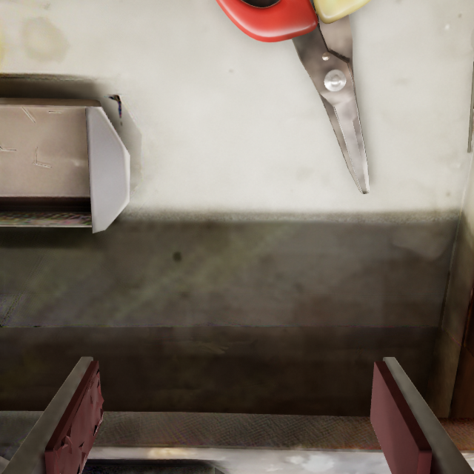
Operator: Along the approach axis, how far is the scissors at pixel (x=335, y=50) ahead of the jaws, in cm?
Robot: 13.5 centimetres
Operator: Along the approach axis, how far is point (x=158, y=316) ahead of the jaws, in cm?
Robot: 16.4 centimetres
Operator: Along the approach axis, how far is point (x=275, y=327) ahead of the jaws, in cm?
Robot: 16.5 centimetres
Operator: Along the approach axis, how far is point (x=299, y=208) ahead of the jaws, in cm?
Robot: 15.3 centimetres
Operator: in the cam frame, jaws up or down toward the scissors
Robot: up
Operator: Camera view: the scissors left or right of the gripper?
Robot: right
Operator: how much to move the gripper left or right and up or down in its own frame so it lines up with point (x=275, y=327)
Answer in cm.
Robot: right 2.4 centimetres, then down 5.7 centimetres
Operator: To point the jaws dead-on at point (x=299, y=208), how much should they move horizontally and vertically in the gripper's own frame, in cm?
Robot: right 3.6 centimetres, then up 2.4 centimetres
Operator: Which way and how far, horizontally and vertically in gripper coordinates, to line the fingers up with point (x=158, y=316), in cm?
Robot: left 5.0 centimetres, then down 4.9 centimetres
